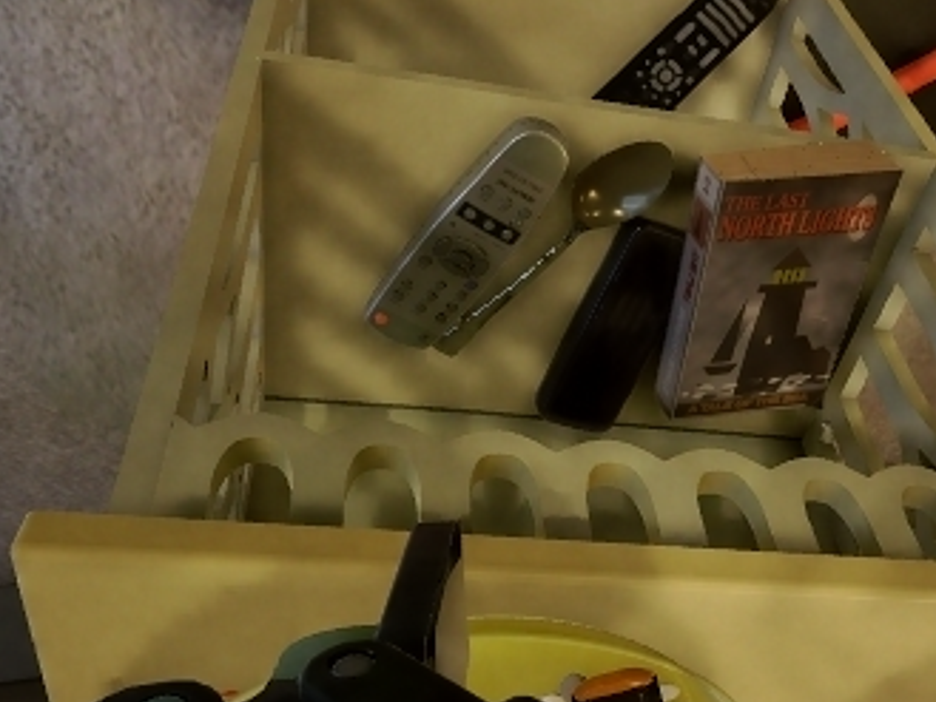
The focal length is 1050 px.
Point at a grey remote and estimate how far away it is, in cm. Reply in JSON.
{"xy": [456, 228], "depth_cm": 57.2}
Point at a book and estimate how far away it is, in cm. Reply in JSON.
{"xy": [780, 279], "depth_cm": 60.1}
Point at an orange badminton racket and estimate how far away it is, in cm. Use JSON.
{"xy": [920, 72], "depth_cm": 96.7}
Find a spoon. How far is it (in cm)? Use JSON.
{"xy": [630, 169], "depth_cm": 57.6}
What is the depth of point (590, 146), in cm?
57.2
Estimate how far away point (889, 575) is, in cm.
31.9
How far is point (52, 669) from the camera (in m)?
0.294
